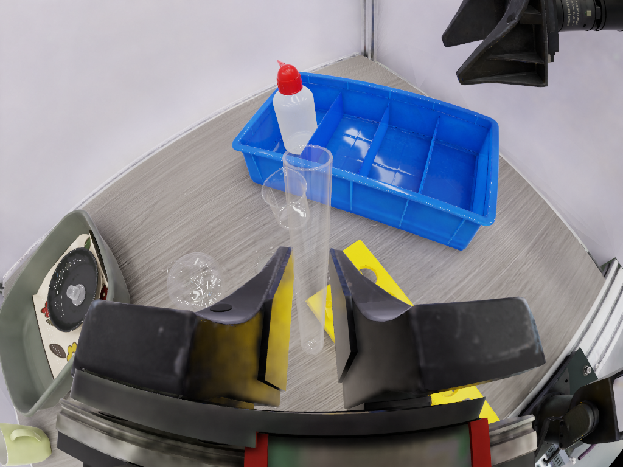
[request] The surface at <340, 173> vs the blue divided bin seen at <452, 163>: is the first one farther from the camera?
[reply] No
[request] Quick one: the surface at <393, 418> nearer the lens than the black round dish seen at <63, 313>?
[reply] Yes
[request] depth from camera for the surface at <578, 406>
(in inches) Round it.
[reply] 6 inches
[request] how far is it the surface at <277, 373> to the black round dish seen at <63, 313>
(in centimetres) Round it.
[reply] 51 centimetres
